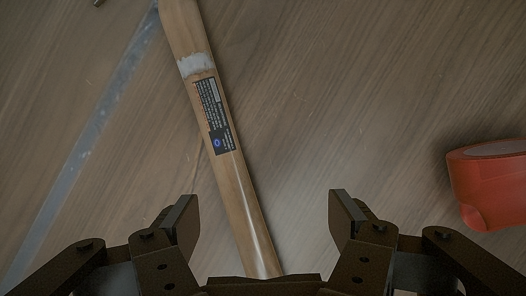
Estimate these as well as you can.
Please give the three-axis offset from the jaws to the hammer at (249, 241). Left by 0.012 meters / down by 0.093 meters / forward by 0.135 meters.
how far till the fingertips are even with the surface at (233, 221) About 0.141 meters.
can u tell if the surface at (233, 221) is left or right of gripper Left.
to reach the surface at (392, 104) the gripper should move how much each direction in its frame Right by 0.132 meters / up by 0.038 meters / forward by 0.173 meters.
